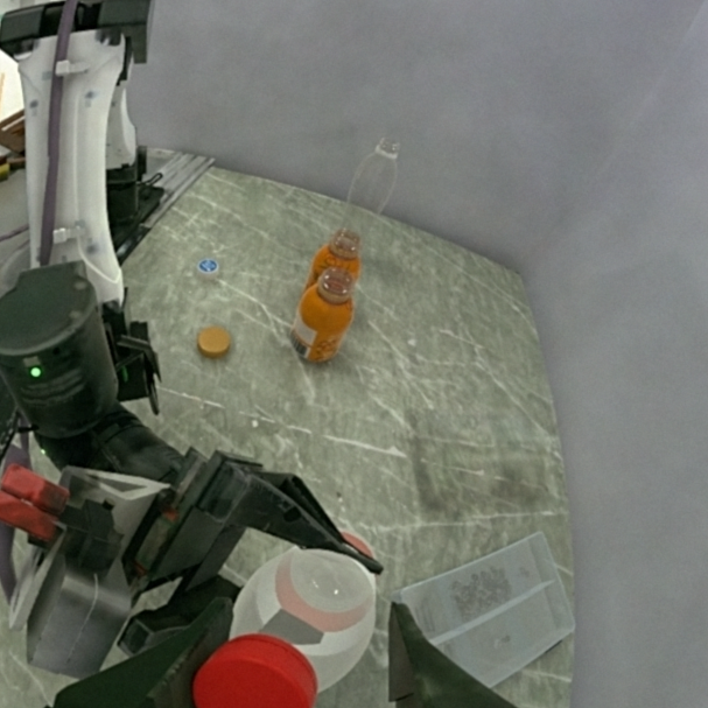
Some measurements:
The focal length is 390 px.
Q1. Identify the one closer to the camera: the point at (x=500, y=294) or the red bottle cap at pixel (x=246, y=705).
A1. The red bottle cap at pixel (x=246, y=705)

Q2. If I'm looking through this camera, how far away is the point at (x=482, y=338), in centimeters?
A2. 62 cm

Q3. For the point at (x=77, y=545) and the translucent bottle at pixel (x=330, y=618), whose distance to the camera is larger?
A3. The translucent bottle at pixel (x=330, y=618)

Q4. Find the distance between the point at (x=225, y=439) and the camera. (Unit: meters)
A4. 0.38 m

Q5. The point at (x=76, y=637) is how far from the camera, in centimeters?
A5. 6 cm

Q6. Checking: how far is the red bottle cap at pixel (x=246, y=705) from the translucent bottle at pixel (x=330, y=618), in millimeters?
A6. 49 mm

